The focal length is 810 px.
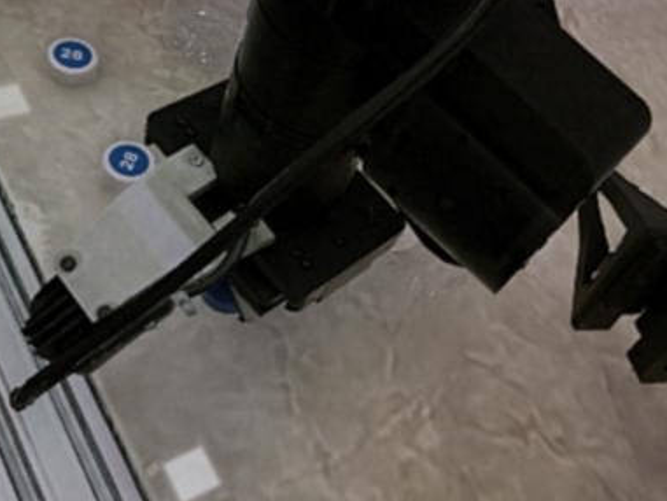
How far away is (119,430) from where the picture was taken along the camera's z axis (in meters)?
0.394

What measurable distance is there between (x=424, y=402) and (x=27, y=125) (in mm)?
278

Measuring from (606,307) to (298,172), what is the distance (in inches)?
8.48

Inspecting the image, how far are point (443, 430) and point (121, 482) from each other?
174 millimetres

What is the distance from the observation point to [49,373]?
0.208 meters

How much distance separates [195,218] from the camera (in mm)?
301

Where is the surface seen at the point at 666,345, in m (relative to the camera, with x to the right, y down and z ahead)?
(0.136, 0.039, 0.336)

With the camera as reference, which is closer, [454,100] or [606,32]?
[454,100]

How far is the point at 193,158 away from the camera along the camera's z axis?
1.030 ft

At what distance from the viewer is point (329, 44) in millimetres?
237

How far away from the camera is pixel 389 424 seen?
0.442m

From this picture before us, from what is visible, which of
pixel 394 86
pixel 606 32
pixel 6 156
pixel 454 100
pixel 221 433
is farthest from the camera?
pixel 606 32

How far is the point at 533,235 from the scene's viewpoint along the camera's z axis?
225 mm

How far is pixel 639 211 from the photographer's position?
334 millimetres

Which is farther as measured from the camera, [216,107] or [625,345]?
[625,345]

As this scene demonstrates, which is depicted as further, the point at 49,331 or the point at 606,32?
the point at 606,32

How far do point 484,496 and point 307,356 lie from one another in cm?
11.9

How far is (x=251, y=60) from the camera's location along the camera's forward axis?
0.263m

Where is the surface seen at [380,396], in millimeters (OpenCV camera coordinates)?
(26, 80, 449)

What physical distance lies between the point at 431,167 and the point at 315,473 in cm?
22.9

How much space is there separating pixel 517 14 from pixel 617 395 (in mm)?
335

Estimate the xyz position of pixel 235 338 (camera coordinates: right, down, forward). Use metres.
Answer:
(-0.053, 0.048, 0.439)

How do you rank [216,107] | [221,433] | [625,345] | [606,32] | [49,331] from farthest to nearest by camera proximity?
[606,32] > [625,345] > [221,433] > [216,107] > [49,331]
